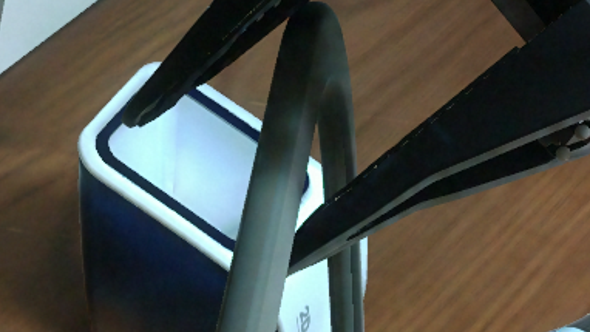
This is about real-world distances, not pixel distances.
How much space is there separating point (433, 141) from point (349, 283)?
0.444 ft

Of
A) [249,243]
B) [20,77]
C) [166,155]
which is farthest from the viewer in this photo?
[20,77]

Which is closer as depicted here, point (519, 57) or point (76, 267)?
point (519, 57)

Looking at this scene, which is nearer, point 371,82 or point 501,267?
point 501,267

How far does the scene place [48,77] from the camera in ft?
4.544

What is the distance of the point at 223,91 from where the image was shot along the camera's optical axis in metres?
1.392

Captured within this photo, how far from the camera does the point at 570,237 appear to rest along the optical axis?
52.14 inches

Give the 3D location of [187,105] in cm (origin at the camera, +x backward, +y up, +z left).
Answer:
(-123.0, 2.5, 4.4)

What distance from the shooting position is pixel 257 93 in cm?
139.4

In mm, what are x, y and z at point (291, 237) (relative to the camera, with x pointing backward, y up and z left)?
(-550, -13, 1)

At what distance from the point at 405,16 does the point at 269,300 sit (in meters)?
0.955

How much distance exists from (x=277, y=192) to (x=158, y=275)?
64.8 cm

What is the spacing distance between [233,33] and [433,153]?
44 mm

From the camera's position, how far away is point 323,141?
65.7 cm

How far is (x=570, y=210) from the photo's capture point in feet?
4.402

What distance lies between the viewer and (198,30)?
0.559 meters

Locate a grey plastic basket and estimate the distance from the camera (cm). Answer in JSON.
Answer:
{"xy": [250, 318], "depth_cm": 50.5}

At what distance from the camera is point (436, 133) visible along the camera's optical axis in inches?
21.69
